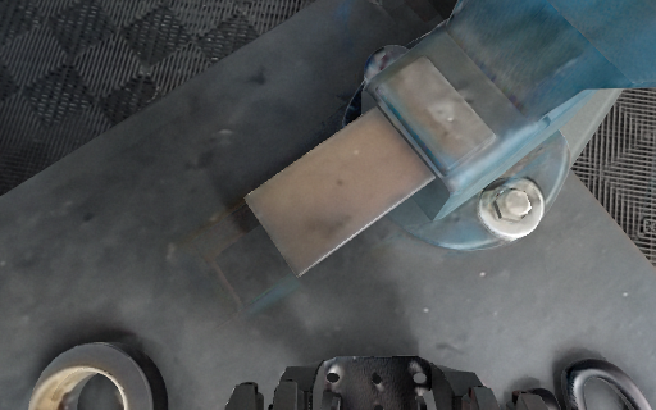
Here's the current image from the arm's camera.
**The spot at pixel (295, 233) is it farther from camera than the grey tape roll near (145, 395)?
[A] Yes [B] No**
B

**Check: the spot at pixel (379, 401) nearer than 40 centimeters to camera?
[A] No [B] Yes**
B

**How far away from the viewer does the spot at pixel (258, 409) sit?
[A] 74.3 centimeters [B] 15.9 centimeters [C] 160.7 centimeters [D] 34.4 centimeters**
B

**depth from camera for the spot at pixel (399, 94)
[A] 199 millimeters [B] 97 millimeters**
A

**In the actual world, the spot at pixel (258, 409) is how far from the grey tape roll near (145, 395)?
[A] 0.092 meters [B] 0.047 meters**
A

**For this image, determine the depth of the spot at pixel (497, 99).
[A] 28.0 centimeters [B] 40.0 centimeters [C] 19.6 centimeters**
C

